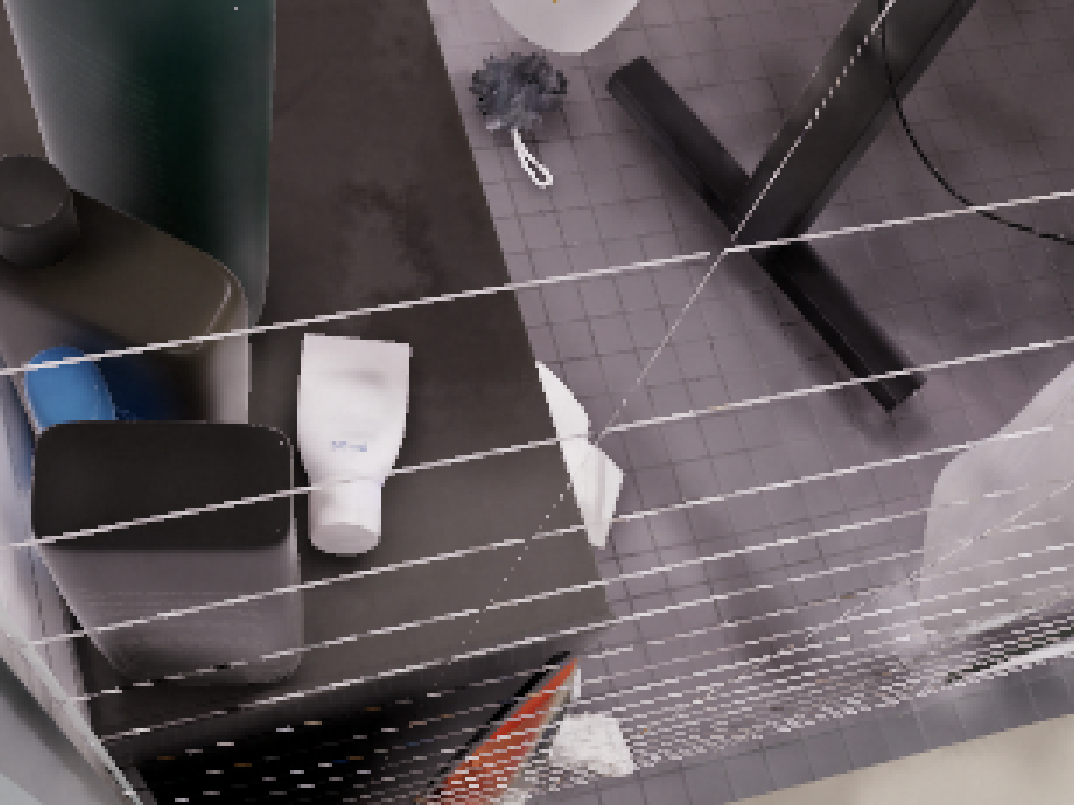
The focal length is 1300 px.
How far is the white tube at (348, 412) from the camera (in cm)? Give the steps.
True span ≈ 4.3 cm
Endpoints: (297, 408), (405, 418)
Span in pixels = √((405 - 297)² + (418 - 408)²) = 108 px
Distance = focal length · true span / span in pixels = 1300 · 4.3 / 108 = 51.8 cm
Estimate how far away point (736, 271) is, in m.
1.687
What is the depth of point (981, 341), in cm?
171.6
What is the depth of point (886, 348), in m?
1.600
